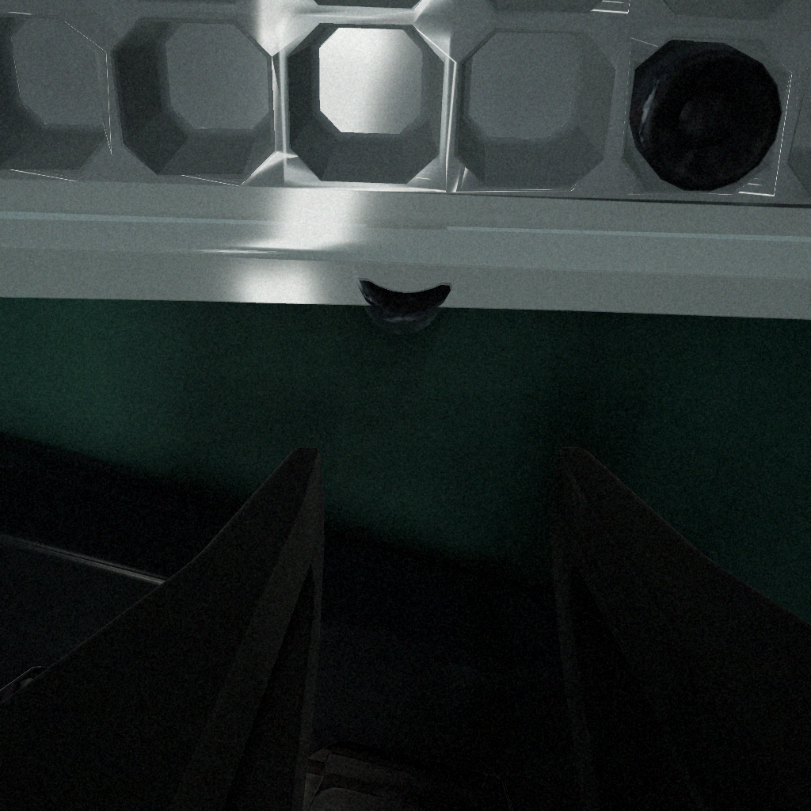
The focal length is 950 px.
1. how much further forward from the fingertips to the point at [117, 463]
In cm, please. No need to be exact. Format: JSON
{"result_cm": 3}
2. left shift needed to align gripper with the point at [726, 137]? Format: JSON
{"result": false}
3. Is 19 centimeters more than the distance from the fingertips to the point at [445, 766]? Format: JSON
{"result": true}
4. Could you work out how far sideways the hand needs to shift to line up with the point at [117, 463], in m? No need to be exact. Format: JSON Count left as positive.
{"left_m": 0.05}
